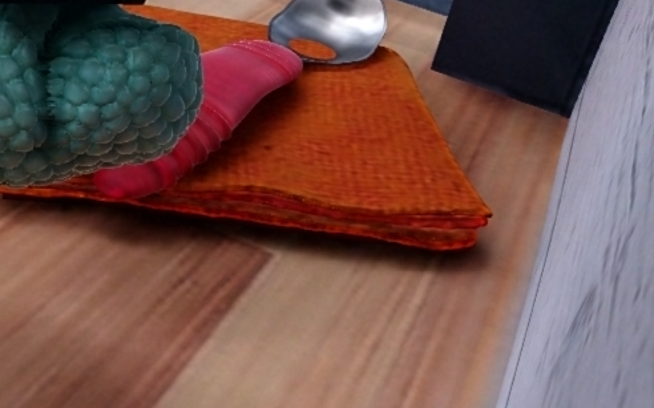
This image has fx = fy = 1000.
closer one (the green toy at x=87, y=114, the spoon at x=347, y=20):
The green toy
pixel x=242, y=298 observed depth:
19 cm
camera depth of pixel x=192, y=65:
14 cm
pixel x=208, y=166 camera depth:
21 cm
